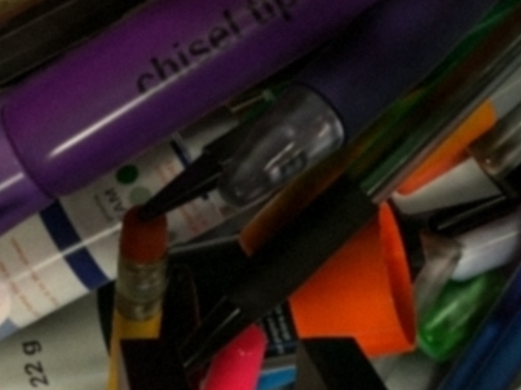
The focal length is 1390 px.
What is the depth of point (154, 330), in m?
0.220
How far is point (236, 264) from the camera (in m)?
0.246
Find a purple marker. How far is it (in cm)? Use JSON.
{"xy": [253, 6], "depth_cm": 19.5}
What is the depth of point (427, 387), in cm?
27.3
